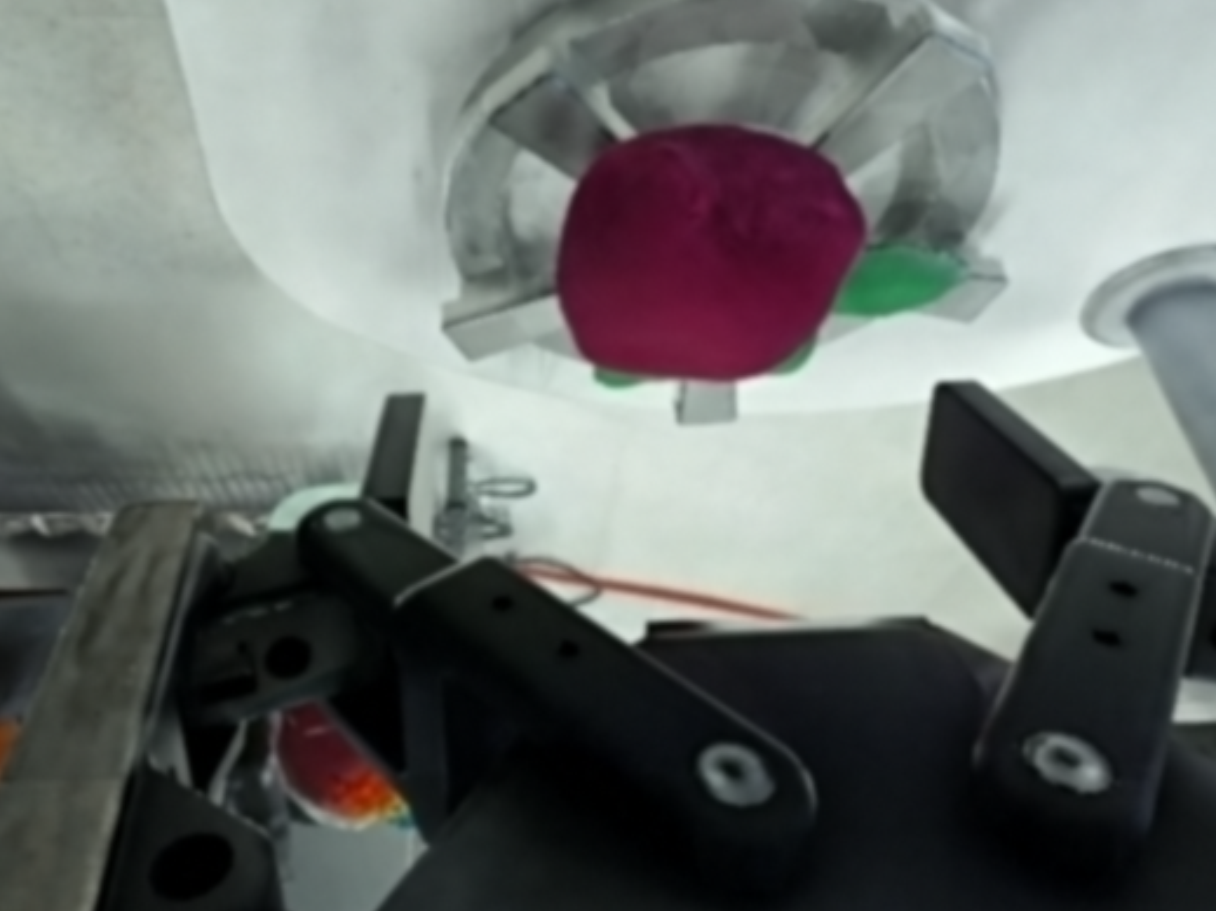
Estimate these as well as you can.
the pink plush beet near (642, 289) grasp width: 1.9 inches
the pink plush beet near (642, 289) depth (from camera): 6.1 inches
